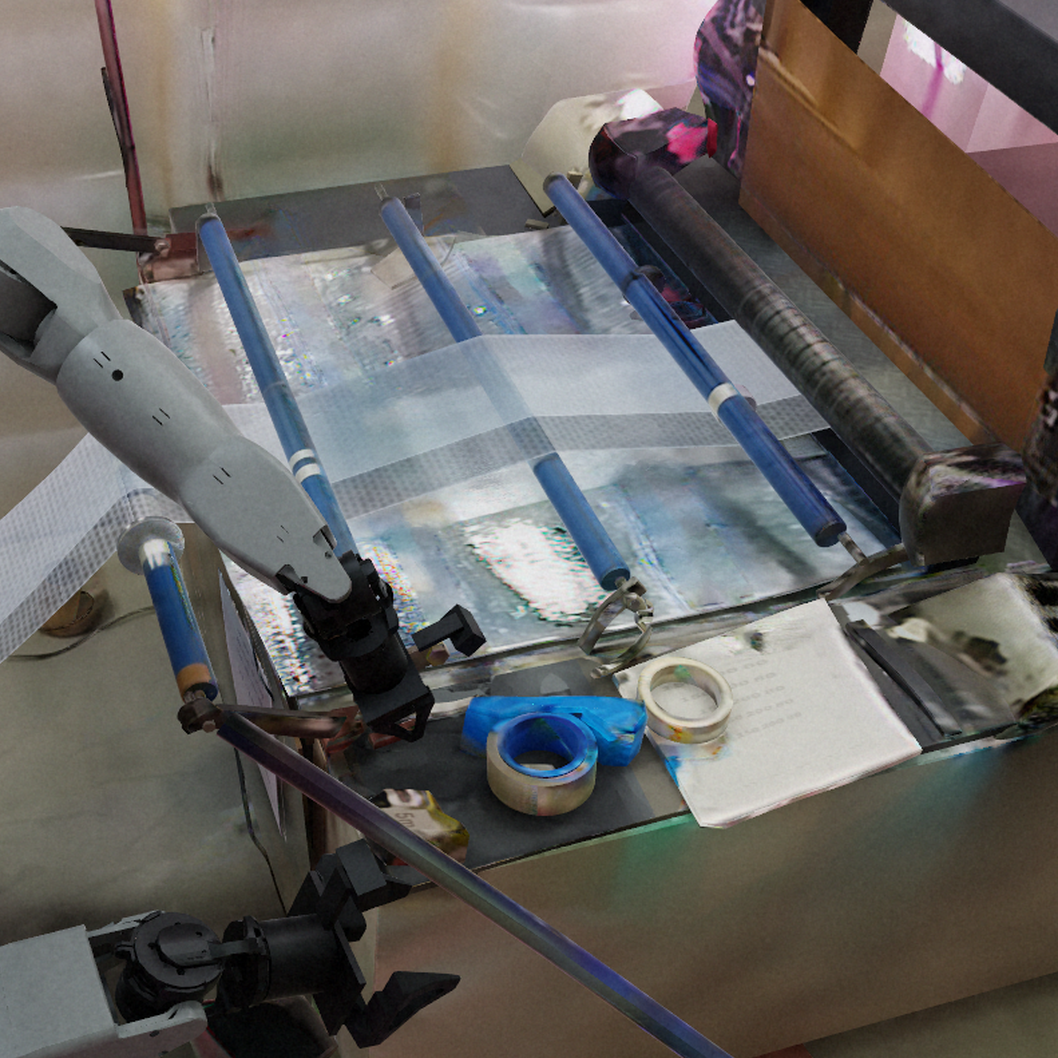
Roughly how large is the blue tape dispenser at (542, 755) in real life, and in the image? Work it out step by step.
Actual size ~ 16.8 cm
Edges: (471, 755), (636, 755)
Size in pixels = 636 - 471 = 165 px
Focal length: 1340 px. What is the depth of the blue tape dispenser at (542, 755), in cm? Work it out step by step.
Distance = focal length * actual size / size in pixels = 1340 * 16.8 / 165 = 136.4 cm
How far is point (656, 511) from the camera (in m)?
1.62
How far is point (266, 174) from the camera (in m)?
2.31
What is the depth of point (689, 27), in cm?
226.4
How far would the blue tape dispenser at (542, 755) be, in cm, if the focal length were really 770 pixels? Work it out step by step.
Distance = focal length * actual size / size in pixels = 770 * 16.8 / 165 = 78.4 cm
